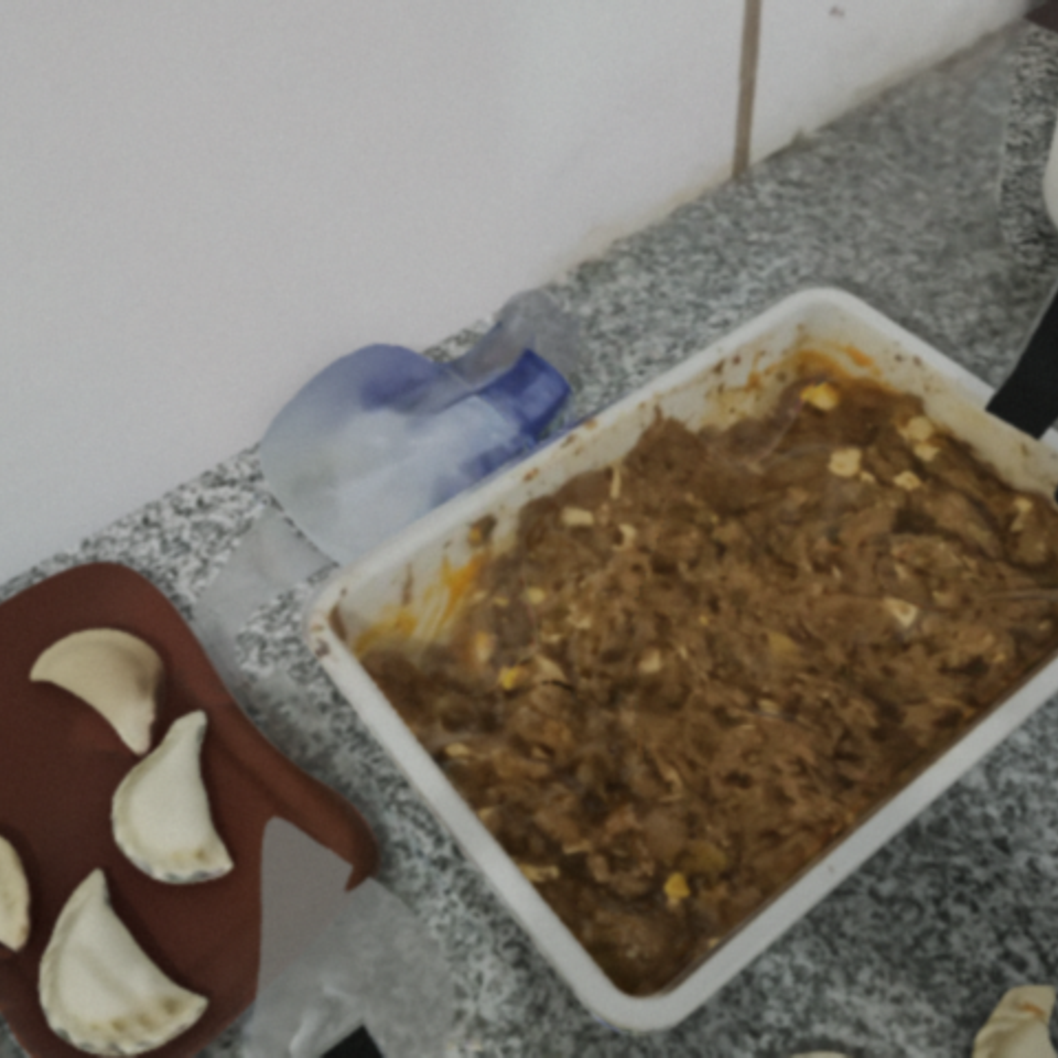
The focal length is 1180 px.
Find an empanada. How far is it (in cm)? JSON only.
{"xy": [100, 655], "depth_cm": 68.4}
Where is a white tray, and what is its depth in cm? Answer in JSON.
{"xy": [470, 571], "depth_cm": 68.8}
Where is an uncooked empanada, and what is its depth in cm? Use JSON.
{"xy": [78, 1003], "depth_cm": 56.0}
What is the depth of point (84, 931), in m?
0.582
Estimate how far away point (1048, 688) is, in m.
0.570
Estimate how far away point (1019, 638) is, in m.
0.630
